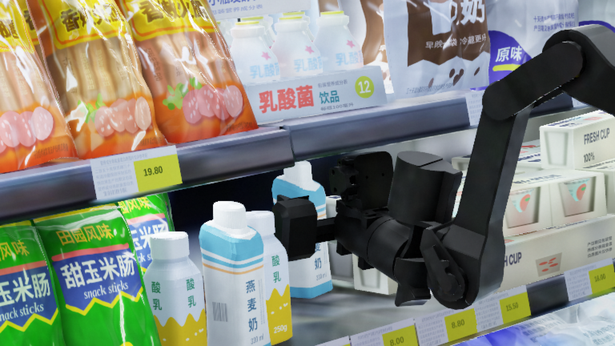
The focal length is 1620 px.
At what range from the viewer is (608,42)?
1492mm

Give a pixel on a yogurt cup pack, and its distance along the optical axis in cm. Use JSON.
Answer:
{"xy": [534, 191], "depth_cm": 186.7}

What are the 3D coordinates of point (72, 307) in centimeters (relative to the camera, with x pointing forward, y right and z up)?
(142.3, -20.7, -11.9)

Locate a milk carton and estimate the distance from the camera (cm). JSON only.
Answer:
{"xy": [245, 297], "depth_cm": 155.2}

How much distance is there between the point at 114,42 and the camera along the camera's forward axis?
1448 mm

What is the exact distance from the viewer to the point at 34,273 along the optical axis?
1391 mm

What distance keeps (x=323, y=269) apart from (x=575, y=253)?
0.30m

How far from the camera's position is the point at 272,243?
162.2 cm

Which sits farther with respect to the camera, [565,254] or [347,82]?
[565,254]

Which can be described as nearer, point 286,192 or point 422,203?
point 422,203

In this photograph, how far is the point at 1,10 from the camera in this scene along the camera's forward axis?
55.46 inches

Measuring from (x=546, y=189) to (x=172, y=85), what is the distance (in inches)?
22.58

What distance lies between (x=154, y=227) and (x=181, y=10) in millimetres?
229

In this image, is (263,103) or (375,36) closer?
(263,103)

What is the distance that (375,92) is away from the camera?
5.494 feet

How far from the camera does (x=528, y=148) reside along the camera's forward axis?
7.100 feet

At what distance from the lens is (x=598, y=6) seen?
1865 mm

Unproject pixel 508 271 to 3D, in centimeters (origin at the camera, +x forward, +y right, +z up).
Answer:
(180.2, 22.4, -10.9)

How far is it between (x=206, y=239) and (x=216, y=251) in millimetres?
16

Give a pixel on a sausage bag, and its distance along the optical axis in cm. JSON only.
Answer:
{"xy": [111, 70], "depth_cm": 143.7}
